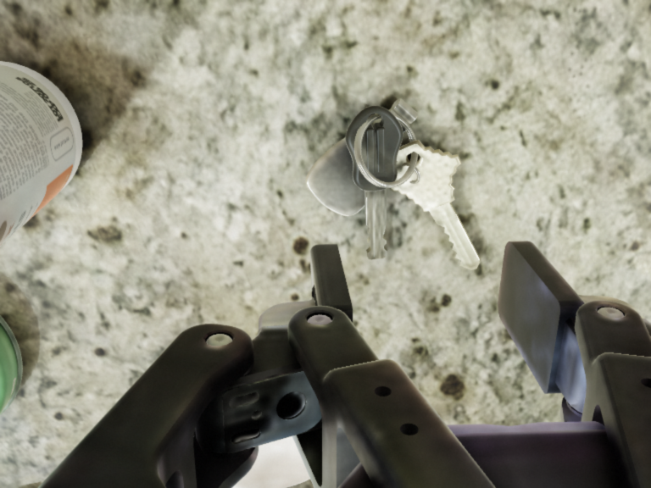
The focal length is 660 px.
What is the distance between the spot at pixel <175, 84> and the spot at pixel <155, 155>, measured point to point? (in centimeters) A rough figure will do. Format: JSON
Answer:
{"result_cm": 3}
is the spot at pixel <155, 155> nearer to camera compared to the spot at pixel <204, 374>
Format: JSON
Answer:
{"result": false}
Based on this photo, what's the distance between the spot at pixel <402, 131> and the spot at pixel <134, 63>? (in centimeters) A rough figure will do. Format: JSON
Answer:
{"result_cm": 10}
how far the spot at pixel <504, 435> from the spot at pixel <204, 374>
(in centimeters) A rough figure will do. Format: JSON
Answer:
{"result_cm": 5}
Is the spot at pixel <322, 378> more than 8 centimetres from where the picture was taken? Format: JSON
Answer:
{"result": true}
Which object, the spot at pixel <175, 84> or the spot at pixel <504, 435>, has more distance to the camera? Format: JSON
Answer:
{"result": "spot at pixel <175, 84>"}
